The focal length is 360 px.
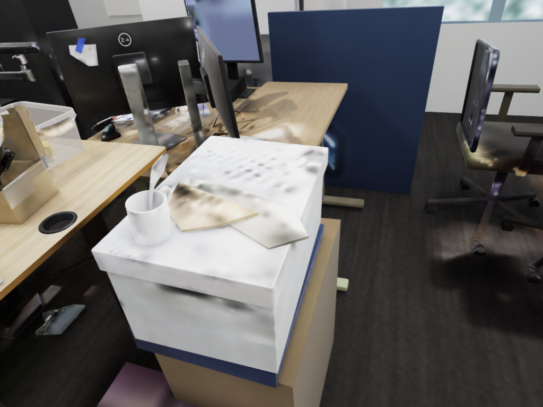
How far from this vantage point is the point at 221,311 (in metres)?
0.629

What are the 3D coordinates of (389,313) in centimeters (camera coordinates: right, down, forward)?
(54.0, 50.6, 163.2)

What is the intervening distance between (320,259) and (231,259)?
468mm

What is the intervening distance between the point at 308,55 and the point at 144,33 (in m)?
0.998

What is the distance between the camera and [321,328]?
1.058 metres

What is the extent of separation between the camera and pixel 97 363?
1.542 meters

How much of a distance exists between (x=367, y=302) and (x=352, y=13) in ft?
4.802

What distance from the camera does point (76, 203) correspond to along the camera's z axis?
1005mm

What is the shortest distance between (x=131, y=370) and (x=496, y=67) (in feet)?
5.578

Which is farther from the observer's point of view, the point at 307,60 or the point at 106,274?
the point at 307,60

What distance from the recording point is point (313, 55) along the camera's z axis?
2.031 m

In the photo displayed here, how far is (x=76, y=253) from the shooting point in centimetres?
214.1

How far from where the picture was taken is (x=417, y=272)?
1.819 metres

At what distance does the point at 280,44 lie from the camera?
2050mm

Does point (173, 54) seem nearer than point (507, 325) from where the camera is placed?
Yes

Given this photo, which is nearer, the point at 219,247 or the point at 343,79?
the point at 219,247

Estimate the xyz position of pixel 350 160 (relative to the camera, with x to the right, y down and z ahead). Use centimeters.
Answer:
(51.9, -28.1, 234.8)
